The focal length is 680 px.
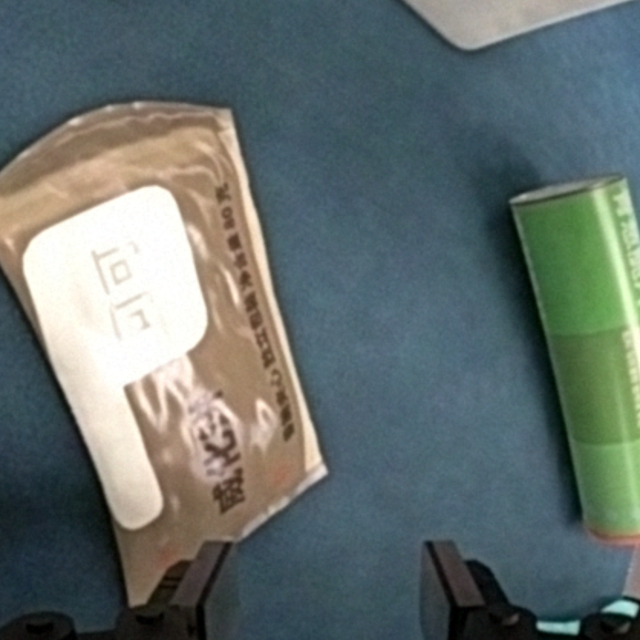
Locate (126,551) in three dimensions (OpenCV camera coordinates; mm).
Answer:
(-68, 80, 221)

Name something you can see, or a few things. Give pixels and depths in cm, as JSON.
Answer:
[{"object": "green snack can", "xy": [607, 421], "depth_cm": 34.7}]

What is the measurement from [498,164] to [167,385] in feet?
0.77

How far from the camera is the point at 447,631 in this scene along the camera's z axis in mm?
112

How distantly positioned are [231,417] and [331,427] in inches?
2.61

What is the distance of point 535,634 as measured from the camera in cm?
9.7

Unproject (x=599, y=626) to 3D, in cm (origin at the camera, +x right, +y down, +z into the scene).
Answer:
(4.6, 4.9, 9.7)

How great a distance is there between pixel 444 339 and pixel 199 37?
0.18 metres

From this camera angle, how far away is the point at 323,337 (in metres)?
0.29

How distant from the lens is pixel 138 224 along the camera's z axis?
21.9cm

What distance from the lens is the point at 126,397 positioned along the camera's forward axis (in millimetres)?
217

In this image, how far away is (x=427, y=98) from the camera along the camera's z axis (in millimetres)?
338

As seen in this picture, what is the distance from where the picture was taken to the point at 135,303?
219 mm

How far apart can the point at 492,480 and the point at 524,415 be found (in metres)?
0.04

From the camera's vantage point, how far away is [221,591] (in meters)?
0.13
